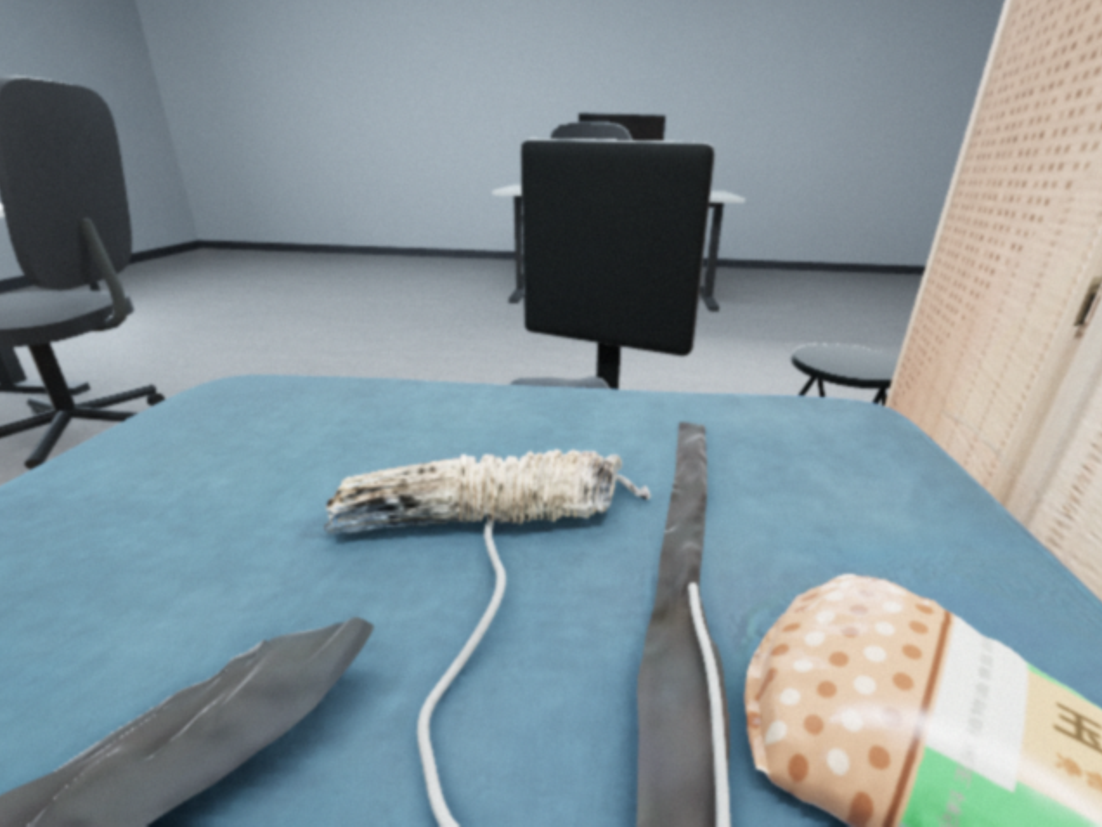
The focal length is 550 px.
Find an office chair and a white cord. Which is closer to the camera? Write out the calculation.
Office chair: pixel (619, 273), depth ≈ 122.4 cm
White cord: pixel (432, 770), depth ≈ 21.3 cm
Comparison: 21.3 < 122.4
Closer: white cord
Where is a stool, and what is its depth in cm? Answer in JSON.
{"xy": [851, 368], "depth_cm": 151.2}
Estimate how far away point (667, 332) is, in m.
1.23
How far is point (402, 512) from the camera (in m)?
0.34
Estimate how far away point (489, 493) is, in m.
0.34
